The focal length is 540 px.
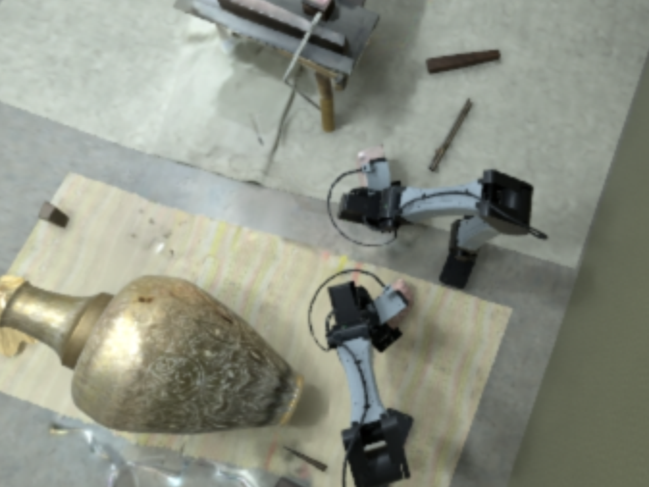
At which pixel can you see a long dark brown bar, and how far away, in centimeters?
[289, 22], 124.8 centimeters

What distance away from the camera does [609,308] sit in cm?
98.4

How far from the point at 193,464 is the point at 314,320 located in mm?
421

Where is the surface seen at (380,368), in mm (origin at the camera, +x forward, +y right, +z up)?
(1320, 151, -308)

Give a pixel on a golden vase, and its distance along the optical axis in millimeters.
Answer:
[208,364], 1112 millimeters

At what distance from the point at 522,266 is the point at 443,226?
23.2 cm

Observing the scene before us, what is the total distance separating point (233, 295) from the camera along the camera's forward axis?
141.1cm

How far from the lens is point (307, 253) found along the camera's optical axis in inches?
55.73

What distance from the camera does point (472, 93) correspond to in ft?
4.841

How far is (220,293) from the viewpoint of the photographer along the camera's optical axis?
1.416 metres

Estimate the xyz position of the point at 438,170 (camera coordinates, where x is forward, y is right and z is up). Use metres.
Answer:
(1.431, 0.319, 0.195)

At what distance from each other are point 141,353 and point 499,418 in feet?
2.630

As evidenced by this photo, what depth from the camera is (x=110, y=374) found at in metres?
1.068

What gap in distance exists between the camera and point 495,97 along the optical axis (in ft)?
4.806

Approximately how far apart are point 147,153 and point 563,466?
1.243m

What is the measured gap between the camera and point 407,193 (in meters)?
1.073
